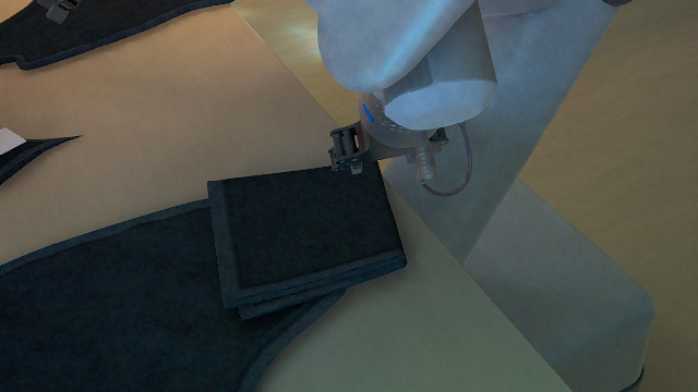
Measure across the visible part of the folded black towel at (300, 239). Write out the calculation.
Actual span: about 15.1 cm
Edges: (216, 251), (396, 227)
Span in pixels = sqrt((396 - 216)^2 + (251 - 227)^2) = 182 px
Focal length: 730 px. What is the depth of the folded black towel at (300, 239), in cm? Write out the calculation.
Depth = focal length * actual span / span in pixels = 730 * 15.1 / 182 = 60.6 cm
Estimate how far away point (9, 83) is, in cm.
90.9
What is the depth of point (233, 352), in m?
0.538
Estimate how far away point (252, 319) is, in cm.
56.3
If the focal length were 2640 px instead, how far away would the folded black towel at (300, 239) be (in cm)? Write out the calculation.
Depth = focal length * actual span / span in pixels = 2640 * 15.1 / 182 = 219.0 cm
